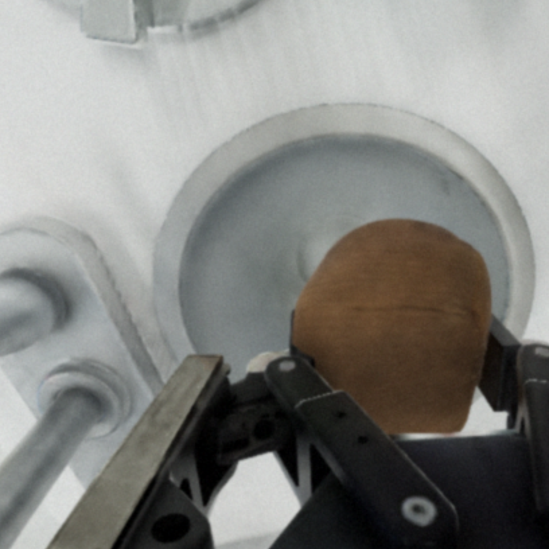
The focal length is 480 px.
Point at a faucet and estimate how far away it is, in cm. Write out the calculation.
Location: (35, 477)
Endpoints: (9, 452), (52, 487)
Size in pixels = sqrt((52 - 9)**2 + (487 - 452)**2) = 55 px
True size ~ 1.9 cm
Depth = focal length * true size / size in pixels = 480 * 1.9 / 55 = 16.6 cm
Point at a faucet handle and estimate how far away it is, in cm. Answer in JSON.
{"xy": [11, 327], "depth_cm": 17.1}
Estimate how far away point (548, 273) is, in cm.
20.7
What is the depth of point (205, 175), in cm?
18.6
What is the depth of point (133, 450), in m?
0.089
